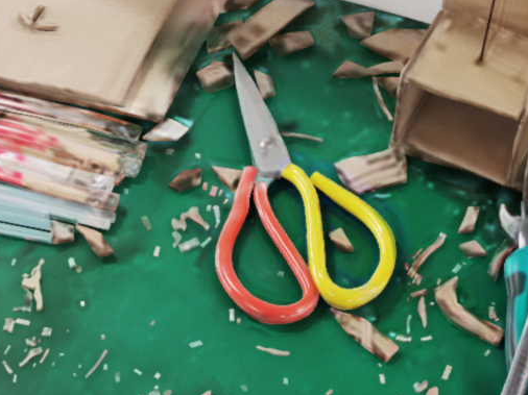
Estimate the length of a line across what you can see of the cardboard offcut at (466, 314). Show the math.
Real size: about 5.1 cm
Opposite edges: (440, 285), (493, 344)
Size in pixels = sqrt((493 - 440)^2 + (344 - 285)^2) = 79 px
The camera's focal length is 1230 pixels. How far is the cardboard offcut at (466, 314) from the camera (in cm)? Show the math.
Distance = focal length * real size / size in pixels = 1230 * 5.1 / 79 = 79.4 cm
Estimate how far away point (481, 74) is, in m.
0.81
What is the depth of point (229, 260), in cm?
78.7
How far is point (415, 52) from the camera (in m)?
0.81
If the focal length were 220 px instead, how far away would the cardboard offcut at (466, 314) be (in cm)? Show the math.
Distance = focal length * real size / size in pixels = 220 * 5.1 / 79 = 14.2 cm
